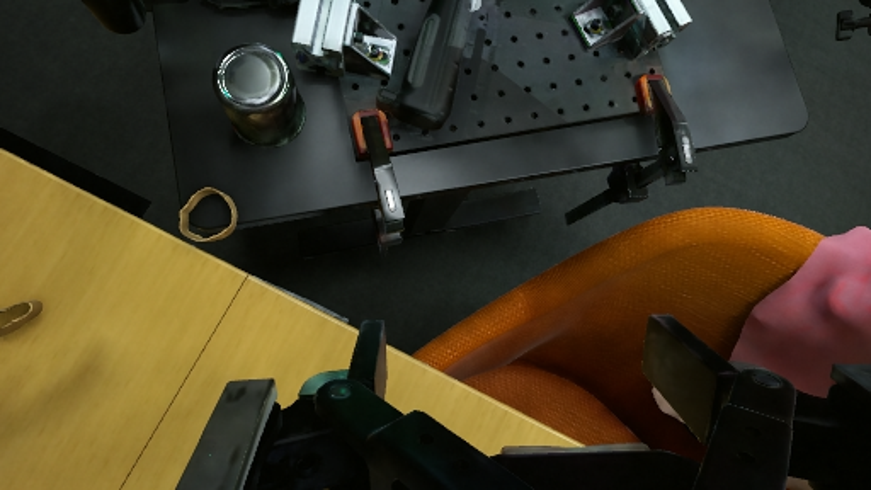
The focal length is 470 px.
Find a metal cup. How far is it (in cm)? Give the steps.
Pixel: (267, 116)
Endpoints: (235, 45), (284, 144)
Size in pixels = √((284 - 235)² + (144 - 45)²) = 110 px
Actual size ≈ 8.2 cm
Distance = focal length · actual size / size in pixels = 470 · 8.2 / 110 = 35.0 cm
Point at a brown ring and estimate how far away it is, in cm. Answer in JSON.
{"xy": [198, 194], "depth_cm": 37.6}
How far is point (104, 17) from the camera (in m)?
0.336
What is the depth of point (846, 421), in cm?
10.5
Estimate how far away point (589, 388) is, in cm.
71.9
